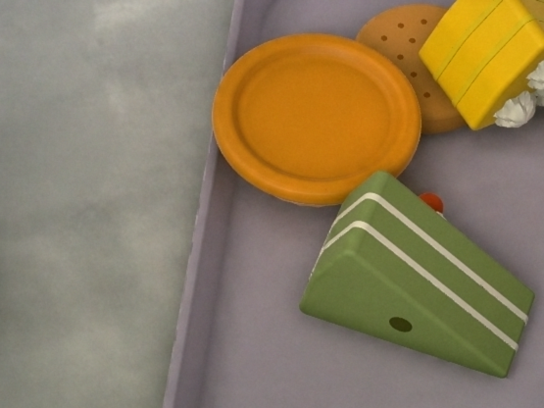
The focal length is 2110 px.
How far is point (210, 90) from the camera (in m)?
0.671
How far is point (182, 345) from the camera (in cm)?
59.7
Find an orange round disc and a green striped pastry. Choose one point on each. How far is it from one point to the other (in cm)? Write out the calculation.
Orange round disc: pixel (345, 105), depth: about 64.1 cm
Green striped pastry: pixel (392, 277), depth: about 59.5 cm
Gap across the image: about 5.3 cm
Depth gap = 64.1 - 59.5 = 4.6 cm
Distance = sqrt(gap across the image^2 + depth gap^2) = sqrt(5.3^2 + 4.6^2) = 7.0 cm
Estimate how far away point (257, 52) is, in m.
0.648
